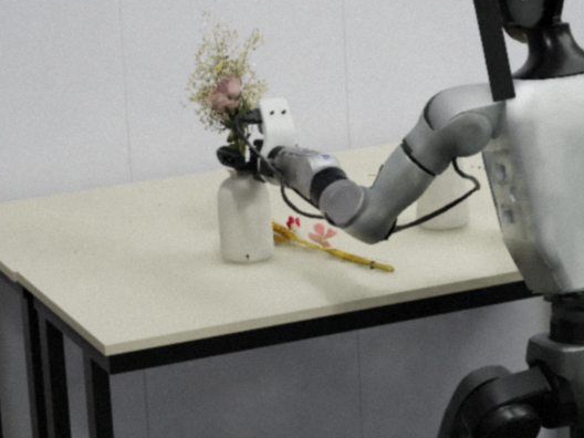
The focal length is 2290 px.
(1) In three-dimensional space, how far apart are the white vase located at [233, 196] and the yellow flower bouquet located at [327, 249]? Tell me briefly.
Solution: I get 0.5 feet.
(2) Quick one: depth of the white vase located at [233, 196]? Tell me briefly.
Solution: Somewhere near 11.0 feet.
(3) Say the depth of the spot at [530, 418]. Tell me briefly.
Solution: 9.9 feet, roughly.
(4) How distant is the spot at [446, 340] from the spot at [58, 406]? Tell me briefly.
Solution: Close to 3.3 feet.
